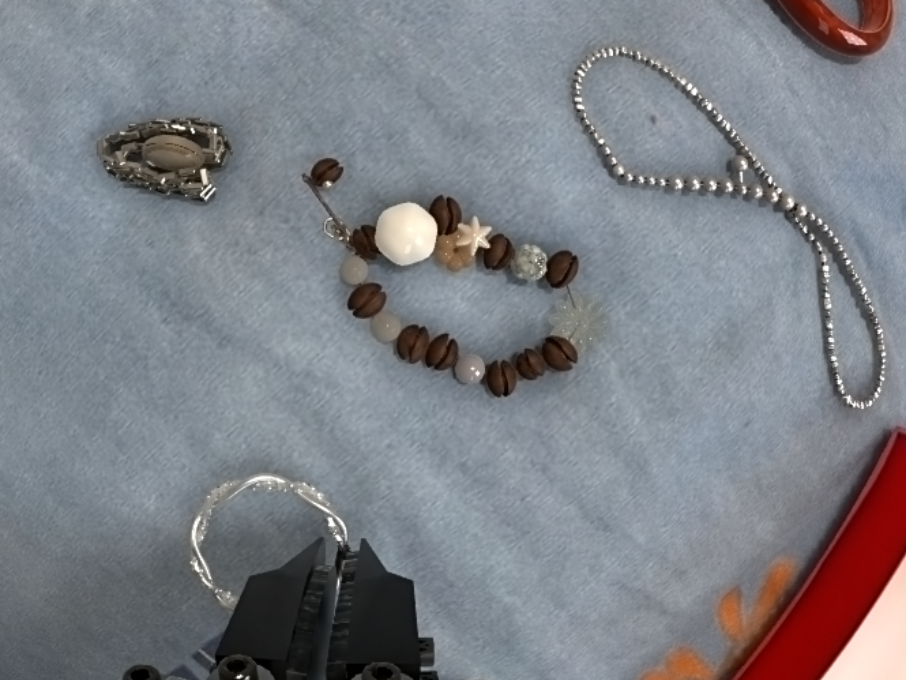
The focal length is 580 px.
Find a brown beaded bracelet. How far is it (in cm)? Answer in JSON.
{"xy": [403, 245], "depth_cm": 15.6}
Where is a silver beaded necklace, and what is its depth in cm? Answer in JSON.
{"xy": [672, 180], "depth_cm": 15.8}
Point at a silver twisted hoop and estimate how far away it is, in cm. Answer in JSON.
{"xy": [333, 517], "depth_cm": 13.3}
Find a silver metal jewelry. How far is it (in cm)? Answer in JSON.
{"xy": [188, 156], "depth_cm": 15.9}
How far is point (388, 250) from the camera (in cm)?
15.9
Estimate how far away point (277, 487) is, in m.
0.132
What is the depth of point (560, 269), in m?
0.164
